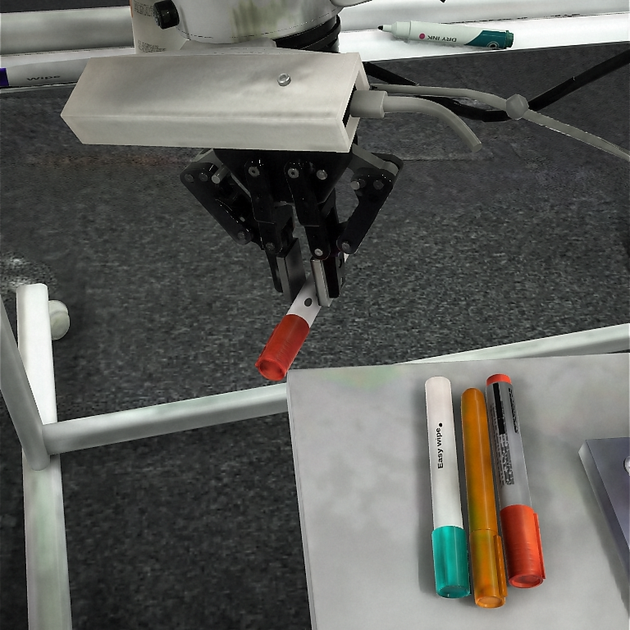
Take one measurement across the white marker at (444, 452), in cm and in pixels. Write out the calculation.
Physical size ≈ 1.6 cm
Edge pixels: (429, 454), (455, 451)
Size in the image = √((455 - 429)² + (454 - 451)²) = 26 px
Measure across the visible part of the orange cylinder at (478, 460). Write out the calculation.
Physical size ≈ 1.6 cm
Edge pixels: (464, 462), (491, 460)
Size in the image = √((491 - 464)² + (462 - 460)²) = 27 px
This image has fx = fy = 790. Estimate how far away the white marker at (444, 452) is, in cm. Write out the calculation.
Distance = focal length × physical size / size in the image = 790 × 1.6 / 26 = 48.6 cm
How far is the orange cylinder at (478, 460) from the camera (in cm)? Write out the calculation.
Distance = focal length × physical size / size in the image = 790 × 1.6 / 27 = 46.8 cm
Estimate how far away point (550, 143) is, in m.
1.989
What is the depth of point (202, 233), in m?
1.682
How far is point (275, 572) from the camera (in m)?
1.202
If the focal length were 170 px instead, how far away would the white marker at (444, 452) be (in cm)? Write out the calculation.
Distance = focal length × physical size / size in the image = 170 × 1.6 / 26 = 10.5 cm
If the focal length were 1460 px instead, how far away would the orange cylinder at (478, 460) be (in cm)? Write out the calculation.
Distance = focal length × physical size / size in the image = 1460 × 1.6 / 27 = 86.5 cm
